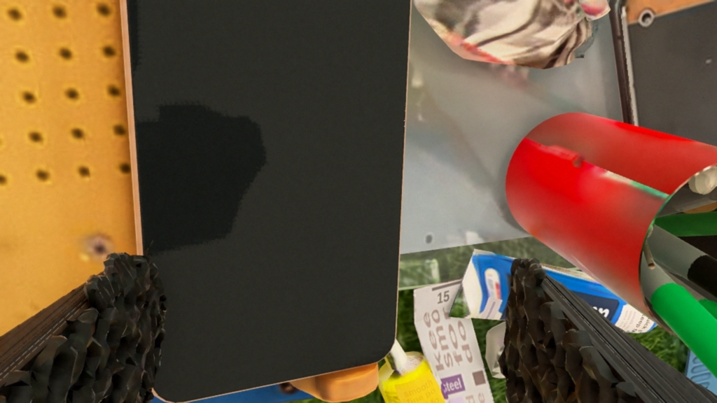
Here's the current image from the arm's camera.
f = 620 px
From where the picture was taken, the spot at pixel [127, 236] is about 17.1 centimeters away.
Between the packet at [456, 371] and the spot at pixel [190, 273], the greater distance from the camera belongs to the packet at [456, 371].
Taking depth into account, the packet at [456, 371] and the spot at pixel [625, 29] are 19.0 centimeters apart.
The segment joining the red tool can at [560, 175] and the spot at pixel [348, 115] has a length of 12.8 centimeters.
The red tool can at [560, 175] sits 26.0 centimeters from the camera.
From the viewpoint of this photo, the spot at pixel [348, 115] is 16.7 centimeters away.
